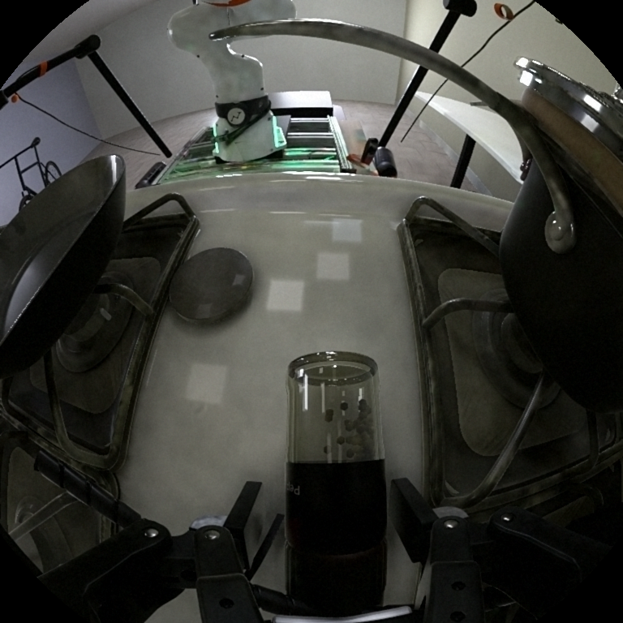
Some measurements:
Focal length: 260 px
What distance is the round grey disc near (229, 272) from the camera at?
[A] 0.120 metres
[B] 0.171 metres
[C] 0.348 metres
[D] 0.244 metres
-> B
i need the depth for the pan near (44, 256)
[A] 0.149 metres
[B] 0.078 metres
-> A
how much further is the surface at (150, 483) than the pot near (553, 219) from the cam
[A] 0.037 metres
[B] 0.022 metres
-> A
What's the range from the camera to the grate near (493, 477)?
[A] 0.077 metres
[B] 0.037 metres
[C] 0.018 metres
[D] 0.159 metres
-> A
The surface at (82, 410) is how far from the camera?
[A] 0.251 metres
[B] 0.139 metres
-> B
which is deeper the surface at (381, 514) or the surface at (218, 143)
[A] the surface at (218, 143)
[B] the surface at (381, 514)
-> A
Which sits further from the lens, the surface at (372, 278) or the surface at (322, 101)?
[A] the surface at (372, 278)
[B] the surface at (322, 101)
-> B
